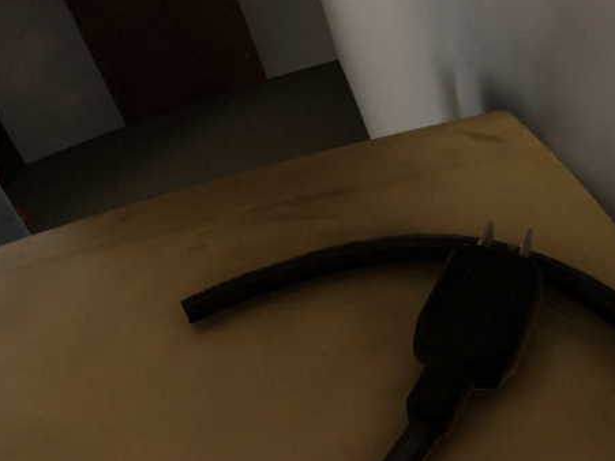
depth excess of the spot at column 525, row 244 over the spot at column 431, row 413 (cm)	2.9
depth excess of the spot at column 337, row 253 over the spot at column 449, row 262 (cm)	3.2
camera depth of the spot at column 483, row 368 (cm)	11.1
